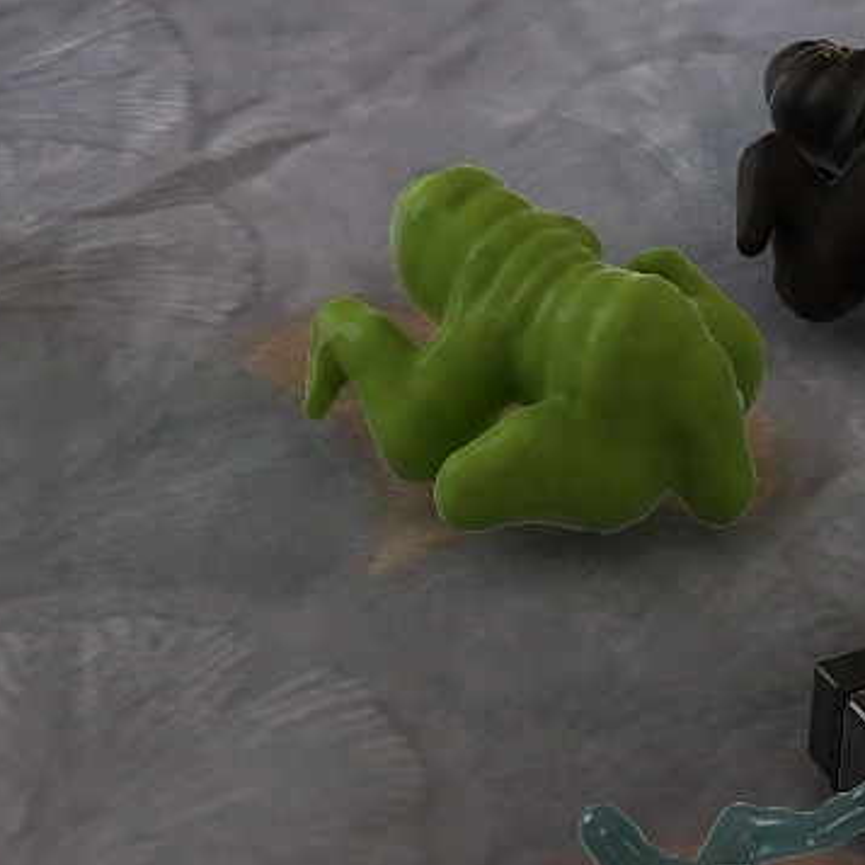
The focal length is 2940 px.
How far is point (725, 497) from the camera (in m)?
0.29
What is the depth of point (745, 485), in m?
0.29
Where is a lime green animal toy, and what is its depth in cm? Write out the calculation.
Location: (599, 338)
Edge pixels: (341, 296), (755, 469)
Apparent size = sqrt((755 - 341)^2 + (469 - 296)^2) = 449 px
Real size ≈ 4.6 cm
Distance = focal length * real size / apparent size = 2940 * 4.6 / 449 = 30.1 cm
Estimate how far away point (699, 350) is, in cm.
28.2
